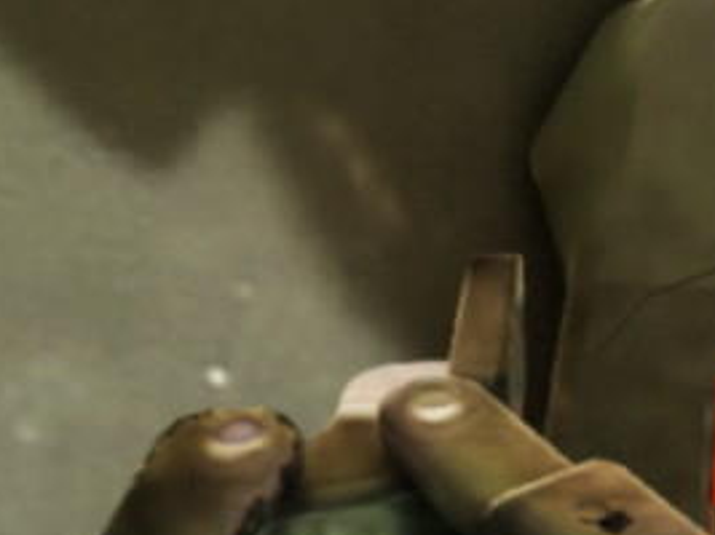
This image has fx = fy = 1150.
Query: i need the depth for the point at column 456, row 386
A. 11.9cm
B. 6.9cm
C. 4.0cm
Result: A.
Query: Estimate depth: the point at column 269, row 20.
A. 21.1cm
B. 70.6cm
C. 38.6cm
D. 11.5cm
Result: A.
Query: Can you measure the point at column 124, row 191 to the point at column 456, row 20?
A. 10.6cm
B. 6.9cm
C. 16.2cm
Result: B.
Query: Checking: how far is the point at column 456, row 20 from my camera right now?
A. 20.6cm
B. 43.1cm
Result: A.
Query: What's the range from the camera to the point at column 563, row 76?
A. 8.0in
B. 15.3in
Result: A.
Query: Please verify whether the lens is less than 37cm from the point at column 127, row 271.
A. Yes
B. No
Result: A.
